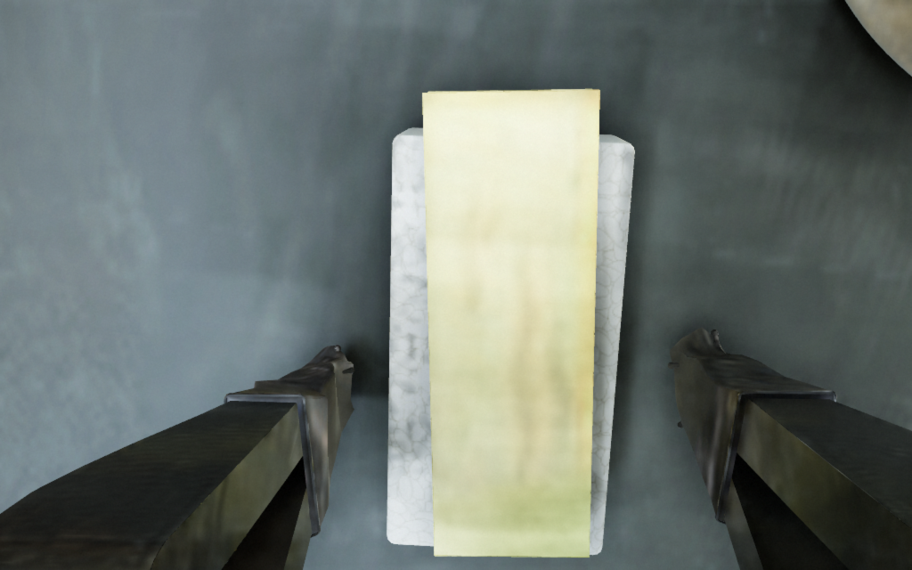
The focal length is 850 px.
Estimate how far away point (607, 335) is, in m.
0.138
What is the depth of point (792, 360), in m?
0.157
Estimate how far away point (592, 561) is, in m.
0.169
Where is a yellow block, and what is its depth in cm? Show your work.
Location: (486, 342)
Edge pixels: (511, 90), (511, 556)
Size in the image = 556 - 90 = 466 px
Physical size: about 7.3 cm
Depth = focal length * physical size / size in the image = 850 * 7.3 / 466 = 13.3 cm
